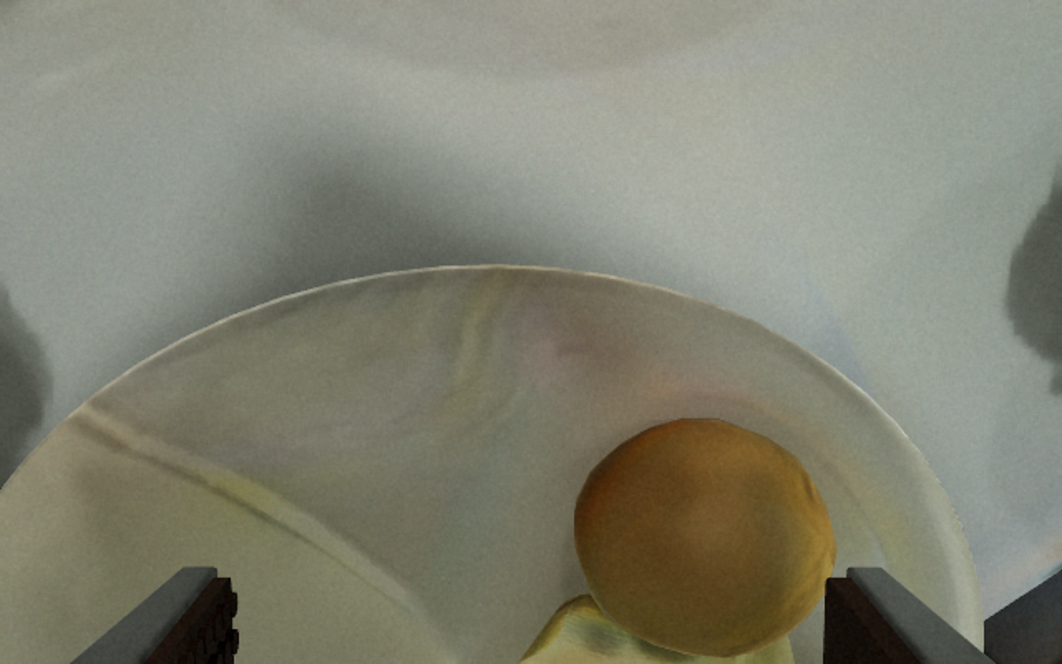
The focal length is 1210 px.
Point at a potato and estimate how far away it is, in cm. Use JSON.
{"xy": [684, 528], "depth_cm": 25.2}
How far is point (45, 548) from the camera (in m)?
0.27
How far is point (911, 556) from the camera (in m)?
0.29
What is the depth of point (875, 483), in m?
0.28
